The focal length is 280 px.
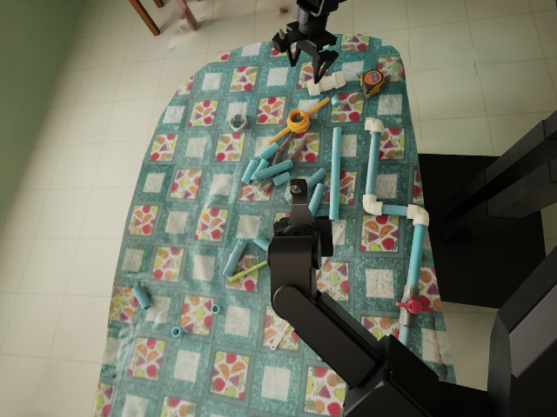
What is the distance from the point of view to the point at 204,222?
2.421ft

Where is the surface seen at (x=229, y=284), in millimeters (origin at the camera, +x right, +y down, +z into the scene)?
(-116, 182, 676)

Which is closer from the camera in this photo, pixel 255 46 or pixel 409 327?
pixel 409 327

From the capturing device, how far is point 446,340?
54.5 centimetres

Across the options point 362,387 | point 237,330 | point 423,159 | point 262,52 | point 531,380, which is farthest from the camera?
point 423,159

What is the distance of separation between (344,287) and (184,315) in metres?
0.381

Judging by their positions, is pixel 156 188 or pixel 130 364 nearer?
pixel 130 364

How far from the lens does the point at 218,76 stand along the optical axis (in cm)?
87.4

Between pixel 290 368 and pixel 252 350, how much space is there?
90mm

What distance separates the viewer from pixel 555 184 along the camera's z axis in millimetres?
518

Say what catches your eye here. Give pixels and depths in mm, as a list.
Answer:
- orange pipe threader (294, 114): 747 mm
- long blue pipe (336, 194): 661 mm
- white pipe coupling (338, 80): 737 mm

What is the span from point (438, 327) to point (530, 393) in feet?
1.016

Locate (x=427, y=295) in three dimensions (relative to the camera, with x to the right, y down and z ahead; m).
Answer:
(0.314, 0.183, 0.575)

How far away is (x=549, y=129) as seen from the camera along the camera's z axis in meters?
0.531

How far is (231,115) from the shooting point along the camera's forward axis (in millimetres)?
820

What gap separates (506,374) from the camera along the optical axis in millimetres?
283

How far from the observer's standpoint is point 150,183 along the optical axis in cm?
81.1

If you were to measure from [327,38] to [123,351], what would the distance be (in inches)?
33.78
